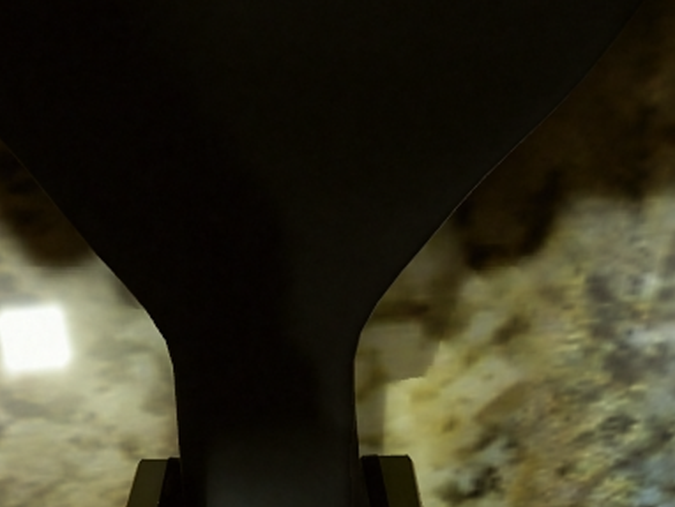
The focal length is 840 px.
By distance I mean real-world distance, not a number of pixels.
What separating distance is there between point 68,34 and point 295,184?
1.15 inches

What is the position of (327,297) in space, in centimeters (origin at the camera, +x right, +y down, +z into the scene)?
(-0.1, 0.6, 10.4)

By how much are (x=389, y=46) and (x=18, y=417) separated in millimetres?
87

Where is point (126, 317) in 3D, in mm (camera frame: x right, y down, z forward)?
(-33, 10, 130)

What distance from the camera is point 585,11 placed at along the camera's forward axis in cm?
9.7

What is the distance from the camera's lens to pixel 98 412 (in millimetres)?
138

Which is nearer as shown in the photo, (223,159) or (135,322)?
(223,159)

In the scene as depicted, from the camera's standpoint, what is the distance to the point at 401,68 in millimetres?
96

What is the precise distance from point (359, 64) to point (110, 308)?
5.8 cm

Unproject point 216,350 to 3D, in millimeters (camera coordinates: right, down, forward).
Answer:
(-15, 12, 105)

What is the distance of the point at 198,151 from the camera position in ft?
0.313

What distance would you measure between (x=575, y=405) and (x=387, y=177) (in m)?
0.074

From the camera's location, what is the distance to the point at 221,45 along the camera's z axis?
92 mm

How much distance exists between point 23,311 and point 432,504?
0.272ft

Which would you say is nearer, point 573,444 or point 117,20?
point 117,20

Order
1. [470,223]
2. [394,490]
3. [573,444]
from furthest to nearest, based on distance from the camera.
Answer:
[573,444] → [470,223] → [394,490]

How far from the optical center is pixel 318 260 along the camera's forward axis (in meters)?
0.102

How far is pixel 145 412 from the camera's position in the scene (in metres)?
0.139

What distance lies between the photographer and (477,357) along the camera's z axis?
0.144 m

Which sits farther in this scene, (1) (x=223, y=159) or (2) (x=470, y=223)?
(2) (x=470, y=223)

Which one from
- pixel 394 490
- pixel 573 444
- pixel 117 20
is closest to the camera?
pixel 117 20

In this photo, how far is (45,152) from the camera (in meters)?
0.093
